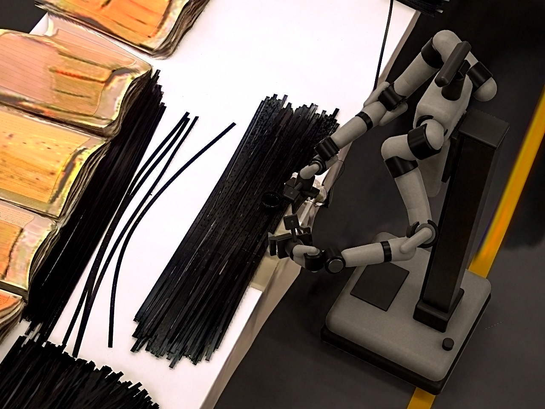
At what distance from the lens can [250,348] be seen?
5025 mm

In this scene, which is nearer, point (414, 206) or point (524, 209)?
point (414, 206)

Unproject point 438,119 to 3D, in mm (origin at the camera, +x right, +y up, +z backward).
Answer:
(492, 250, -4043)

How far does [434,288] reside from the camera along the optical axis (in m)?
4.759

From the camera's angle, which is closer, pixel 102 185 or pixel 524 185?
pixel 102 185

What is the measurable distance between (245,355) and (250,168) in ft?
2.714

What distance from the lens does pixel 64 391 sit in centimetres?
391.4

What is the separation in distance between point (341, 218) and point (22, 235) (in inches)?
61.84

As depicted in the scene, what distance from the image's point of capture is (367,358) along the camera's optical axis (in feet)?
16.179

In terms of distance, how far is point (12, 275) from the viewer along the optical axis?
417.2 centimetres

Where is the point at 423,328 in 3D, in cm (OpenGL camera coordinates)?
(54.0, -44.3, -489.1)

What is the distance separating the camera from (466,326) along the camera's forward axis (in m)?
4.918

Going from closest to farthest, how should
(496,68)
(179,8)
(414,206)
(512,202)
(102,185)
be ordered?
(414,206)
(102,185)
(179,8)
(512,202)
(496,68)

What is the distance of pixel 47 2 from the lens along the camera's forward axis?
16.107ft

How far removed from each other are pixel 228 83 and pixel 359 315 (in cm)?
95.6

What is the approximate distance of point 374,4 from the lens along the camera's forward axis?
502.0 centimetres

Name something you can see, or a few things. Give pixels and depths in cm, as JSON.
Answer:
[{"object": "black straps", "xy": [249, 161], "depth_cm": 454.6}, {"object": "black strap", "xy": [188, 276], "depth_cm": 425.8}]

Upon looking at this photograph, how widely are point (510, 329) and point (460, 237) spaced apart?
0.794 m
